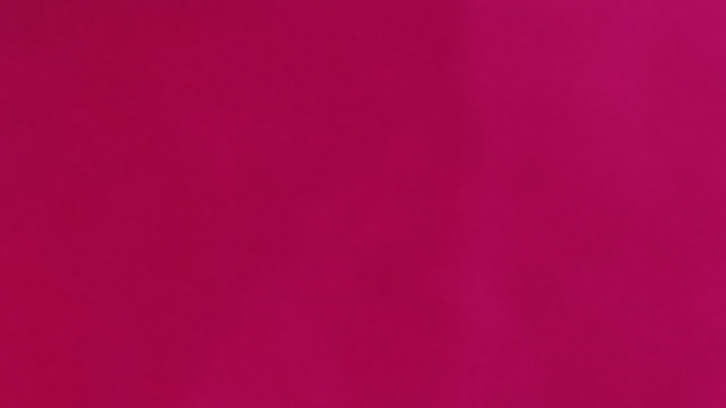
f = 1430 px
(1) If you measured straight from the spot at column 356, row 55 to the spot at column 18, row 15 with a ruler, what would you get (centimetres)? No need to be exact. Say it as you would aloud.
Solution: Four centimetres
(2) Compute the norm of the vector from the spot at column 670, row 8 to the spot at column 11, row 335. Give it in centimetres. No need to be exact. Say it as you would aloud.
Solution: Six centimetres
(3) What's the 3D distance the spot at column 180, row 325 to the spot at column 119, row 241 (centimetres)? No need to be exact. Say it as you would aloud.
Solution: Two centimetres
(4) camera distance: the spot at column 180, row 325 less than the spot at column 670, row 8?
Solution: Nope
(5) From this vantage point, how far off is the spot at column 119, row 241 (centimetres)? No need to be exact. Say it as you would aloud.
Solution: Fourteen centimetres
